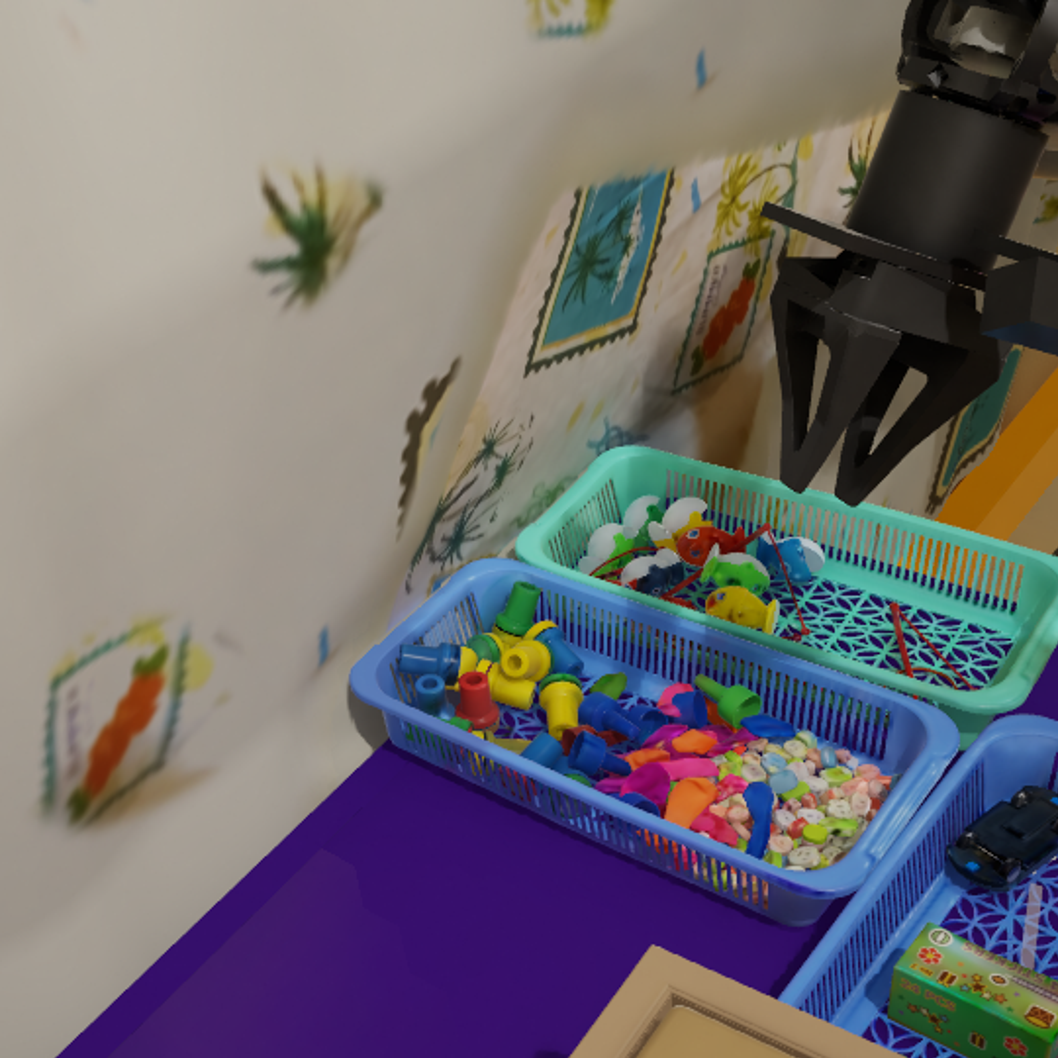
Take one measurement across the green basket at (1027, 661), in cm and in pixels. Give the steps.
Physical size: about 27.8 cm
Edges: (586, 472), (1043, 668)
Apparent size = sqrt((1043 - 586)^2 + (668 - 472)^2) = 497 px
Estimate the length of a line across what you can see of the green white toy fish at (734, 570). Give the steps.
Physical size: about 3.6 cm
Edges: (705, 562), (769, 580)
Apparent size = sqrt((769 - 705)^2 + (580 - 562)^2) = 66 px
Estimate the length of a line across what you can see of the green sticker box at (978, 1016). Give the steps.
Physical size: about 4.3 cm
Edges: (962, 1054), (1005, 958)
Apparent size = sqrt((1005 - 962)^2 + (1054 - 958)^2) = 105 px
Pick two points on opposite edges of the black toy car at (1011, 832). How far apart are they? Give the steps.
Physical size: about 3.6 cm
Edges: (992, 807), (1038, 868)
Apparent size = sqrt((1038 - 992)^2 + (868 - 807)^2) = 76 px
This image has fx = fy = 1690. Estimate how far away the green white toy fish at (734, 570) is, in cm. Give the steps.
Distance = focal length * physical size / apparent size = 1690 * 3.6 / 66 = 92.2 cm
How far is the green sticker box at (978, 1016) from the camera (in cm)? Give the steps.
Distance = focal length * physical size / apparent size = 1690 * 4.3 / 105 = 69.2 cm
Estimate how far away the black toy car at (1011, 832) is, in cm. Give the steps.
Distance = focal length * physical size / apparent size = 1690 * 3.6 / 76 = 80.1 cm
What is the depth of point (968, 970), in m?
0.68
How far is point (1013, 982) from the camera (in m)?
0.68
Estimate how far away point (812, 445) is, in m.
0.66
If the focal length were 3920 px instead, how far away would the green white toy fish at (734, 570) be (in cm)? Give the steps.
Distance = focal length * physical size / apparent size = 3920 * 3.6 / 66 = 213.8 cm
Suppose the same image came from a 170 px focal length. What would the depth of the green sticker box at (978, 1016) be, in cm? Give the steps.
Distance = focal length * physical size / apparent size = 170 * 4.3 / 105 = 7.0 cm
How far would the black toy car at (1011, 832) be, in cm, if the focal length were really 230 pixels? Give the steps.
Distance = focal length * physical size / apparent size = 230 * 3.6 / 76 = 10.9 cm
